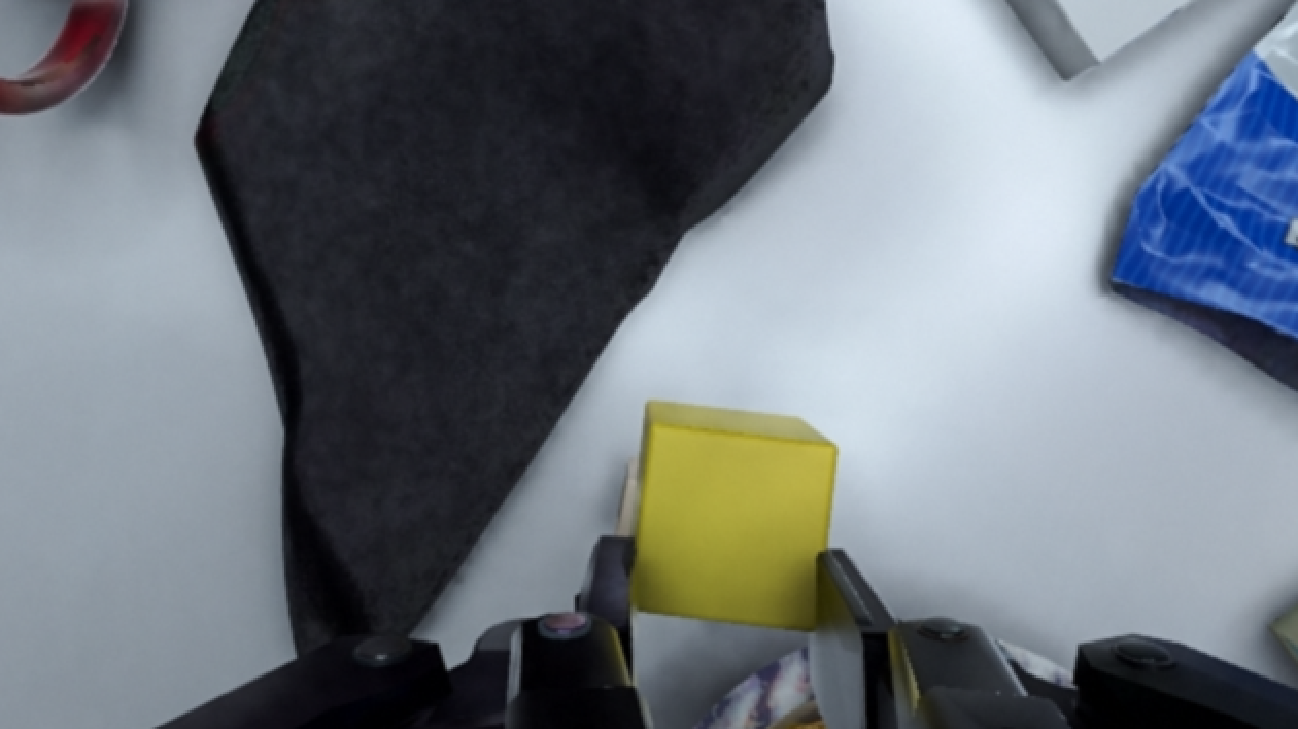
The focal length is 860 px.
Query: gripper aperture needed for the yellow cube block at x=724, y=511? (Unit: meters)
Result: 0.032m.
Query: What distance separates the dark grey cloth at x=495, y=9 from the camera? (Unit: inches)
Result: 10.0in.
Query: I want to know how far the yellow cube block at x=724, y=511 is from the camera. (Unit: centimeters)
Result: 13.2cm.
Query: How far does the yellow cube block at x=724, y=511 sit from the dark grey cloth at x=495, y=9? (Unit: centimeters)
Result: 17.5cm.
